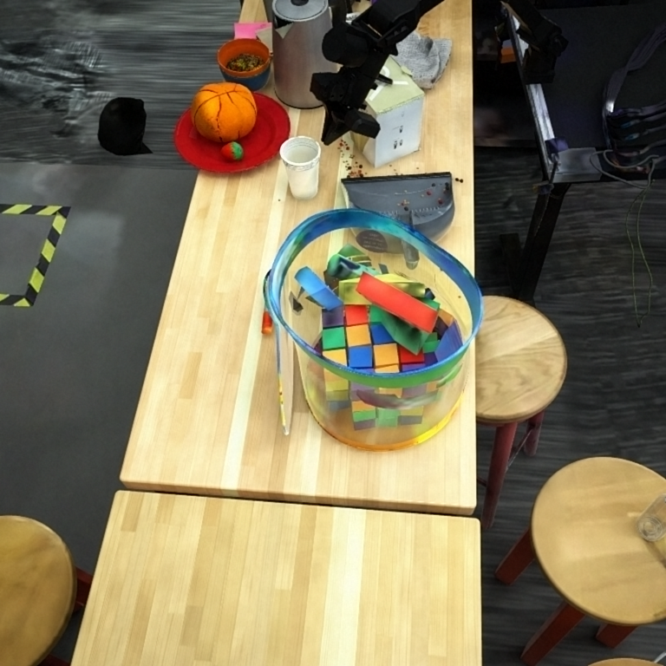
deeper of the orange toy pumpkin @ [227, 114] and the spot at [404, 627]: orange toy pumpkin @ [227, 114]
measured distance the stool @ [596, 536] to the spot at [124, 110] (meters): 2.32
measured depth of the stool @ [596, 536] (meters): 1.44
